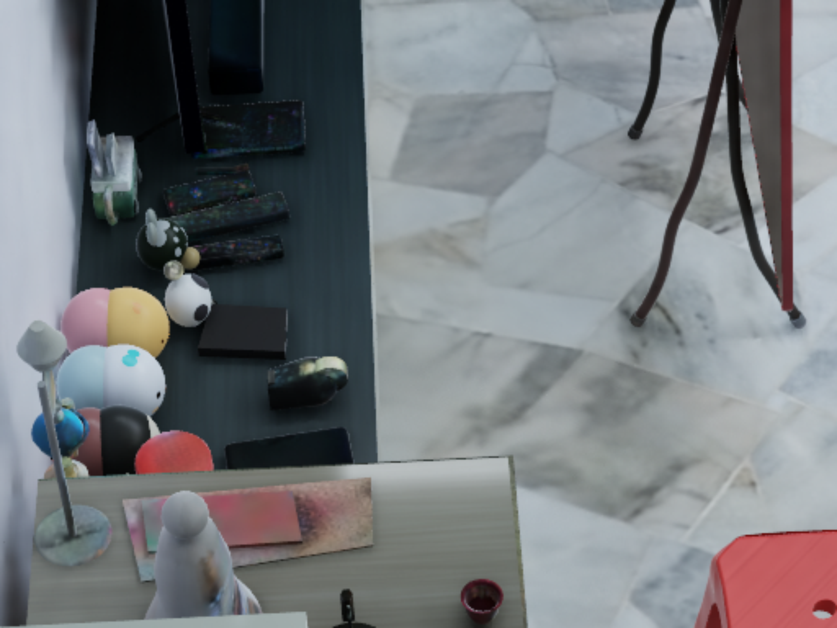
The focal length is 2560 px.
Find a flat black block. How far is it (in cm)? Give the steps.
Pixel: (264, 329)
Edge pixels: (202, 329), (286, 334)
Apparent span = sqrt((286 - 202)^2 + (334 - 329)^2) = 84 px
True span: about 12.2 cm
Distance = focal length * true span / apparent span = 2560 * 12.2 / 84 = 371.8 cm
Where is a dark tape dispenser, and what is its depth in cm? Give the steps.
Pixel: (319, 375)
Edge pixels: (268, 385), (348, 378)
Apparent span = sqrt((348 - 268)^2 + (385 - 378)^2) = 80 px
True span: about 11.2 cm
Distance = focal length * true span / apparent span = 2560 * 11.2 / 80 = 358.4 cm
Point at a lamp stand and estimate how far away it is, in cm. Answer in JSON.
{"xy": [62, 530], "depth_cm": 305.1}
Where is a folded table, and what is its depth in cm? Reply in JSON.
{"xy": [764, 36], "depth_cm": 401.4}
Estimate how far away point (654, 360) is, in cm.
443.6
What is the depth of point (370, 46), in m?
5.020
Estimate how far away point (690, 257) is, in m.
4.602
